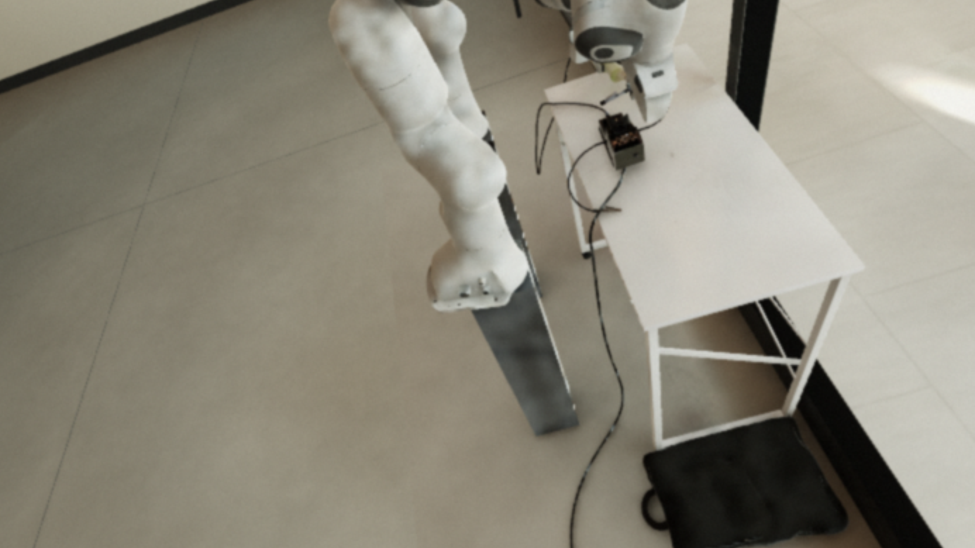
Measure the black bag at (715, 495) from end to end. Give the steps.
True span ≈ 46.1 cm
Edge pixels: (642, 512), (822, 471)
Span in the image = √((822 - 642)² + (512 - 471)²) = 185 px
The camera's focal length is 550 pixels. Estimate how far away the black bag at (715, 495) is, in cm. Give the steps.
Depth = focal length × true span / span in the image = 550 × 46.1 / 185 = 137.1 cm
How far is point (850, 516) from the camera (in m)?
1.392
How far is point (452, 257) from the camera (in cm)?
110.0
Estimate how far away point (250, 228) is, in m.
2.726
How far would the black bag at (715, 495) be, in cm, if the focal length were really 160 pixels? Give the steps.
Depth = focal length × true span / span in the image = 160 × 46.1 / 185 = 39.9 cm
